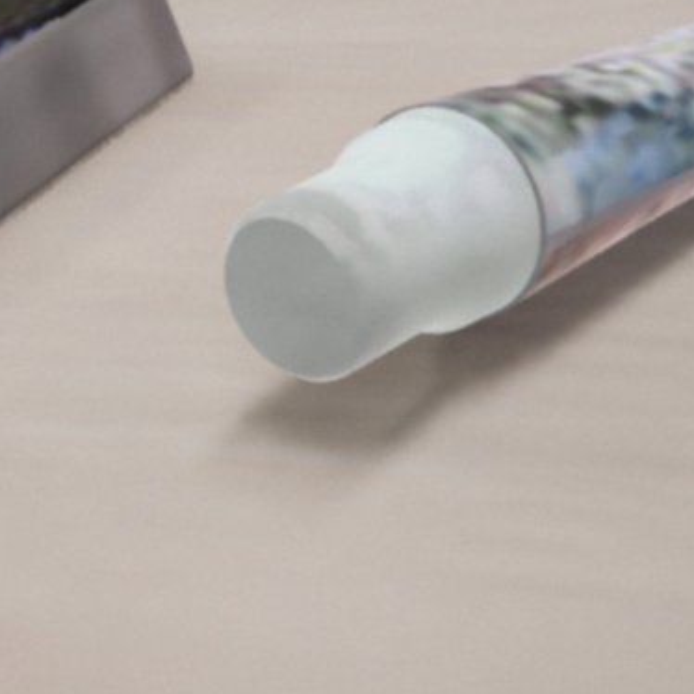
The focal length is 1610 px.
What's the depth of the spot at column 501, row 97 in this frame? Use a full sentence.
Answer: The depth of the spot at column 501, row 97 is 0.226 meters.
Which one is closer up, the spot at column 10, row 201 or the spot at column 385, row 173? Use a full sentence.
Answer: In the comparison between the spot at column 10, row 201 and the spot at column 385, row 173, the closer to the camera is the spot at column 385, row 173.
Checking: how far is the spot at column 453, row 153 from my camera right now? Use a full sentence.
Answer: The image puts the spot at column 453, row 153 at a depth of 0.210 meters.
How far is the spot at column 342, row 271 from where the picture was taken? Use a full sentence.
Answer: The spot at column 342, row 271 is at a depth of 0.193 meters.
